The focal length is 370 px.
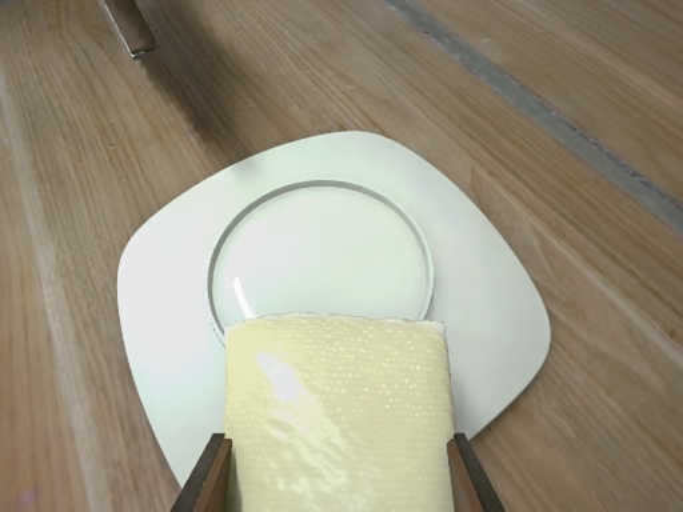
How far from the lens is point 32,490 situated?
174 mm

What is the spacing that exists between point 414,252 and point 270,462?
127mm

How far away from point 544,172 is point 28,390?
337 millimetres

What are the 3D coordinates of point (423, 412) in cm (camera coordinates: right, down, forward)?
(2.5, 4.8, 11.5)

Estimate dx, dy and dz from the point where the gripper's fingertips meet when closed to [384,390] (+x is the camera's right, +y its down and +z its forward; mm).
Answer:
(15, -21, 0)

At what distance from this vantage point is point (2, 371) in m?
0.202

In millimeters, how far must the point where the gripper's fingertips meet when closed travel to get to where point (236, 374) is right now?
42

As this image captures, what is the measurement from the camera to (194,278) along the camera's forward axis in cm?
20.2

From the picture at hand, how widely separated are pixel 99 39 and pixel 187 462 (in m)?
0.382

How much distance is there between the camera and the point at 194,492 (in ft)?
0.311

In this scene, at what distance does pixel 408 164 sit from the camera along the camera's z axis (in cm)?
24.6

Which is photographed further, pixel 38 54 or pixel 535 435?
pixel 38 54

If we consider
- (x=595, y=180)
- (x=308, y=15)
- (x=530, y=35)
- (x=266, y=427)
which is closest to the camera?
(x=266, y=427)

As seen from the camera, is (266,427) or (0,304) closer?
(266,427)

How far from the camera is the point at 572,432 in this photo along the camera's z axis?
17.9 cm

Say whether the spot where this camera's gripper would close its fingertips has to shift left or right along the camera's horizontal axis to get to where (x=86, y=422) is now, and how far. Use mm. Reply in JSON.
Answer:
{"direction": "left", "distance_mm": 129}

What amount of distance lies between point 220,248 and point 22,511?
0.491ft

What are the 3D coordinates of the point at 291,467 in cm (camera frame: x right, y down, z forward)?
(-1.5, 6.1, 10.8)

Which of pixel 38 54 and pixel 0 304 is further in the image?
pixel 38 54

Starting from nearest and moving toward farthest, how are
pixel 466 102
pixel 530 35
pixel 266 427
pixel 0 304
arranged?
1. pixel 266 427
2. pixel 0 304
3. pixel 466 102
4. pixel 530 35

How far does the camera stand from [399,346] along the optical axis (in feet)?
0.413

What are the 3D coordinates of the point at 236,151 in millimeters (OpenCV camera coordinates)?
(-77, -77, 275)

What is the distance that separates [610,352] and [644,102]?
8.39 inches

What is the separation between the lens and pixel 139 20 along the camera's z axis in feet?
0.705

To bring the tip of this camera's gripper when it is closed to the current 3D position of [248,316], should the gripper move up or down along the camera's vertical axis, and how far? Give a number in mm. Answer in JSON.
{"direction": "up", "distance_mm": 33}

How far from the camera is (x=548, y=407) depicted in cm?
18.5

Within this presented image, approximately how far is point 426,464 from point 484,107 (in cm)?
26.7
